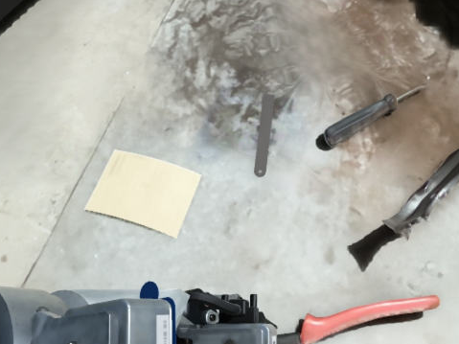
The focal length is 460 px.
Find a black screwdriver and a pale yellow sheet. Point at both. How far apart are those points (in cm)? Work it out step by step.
Black screwdriver: pixel (355, 120), depth ≈ 47.7 cm
Pale yellow sheet: pixel (169, 186), depth ≈ 46.5 cm
Gap in the image plane ≈ 20.0 cm
Depth gap = 47.7 − 46.5 = 1.2 cm
Distance = √(gap in the image plane² + depth gap²) = √(20.0² + 1.2²) = 20.0 cm
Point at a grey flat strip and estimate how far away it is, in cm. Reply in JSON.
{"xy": [266, 103], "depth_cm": 50.4}
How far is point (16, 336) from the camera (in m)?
0.192
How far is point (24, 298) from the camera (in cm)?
21.0
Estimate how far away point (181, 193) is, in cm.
46.3
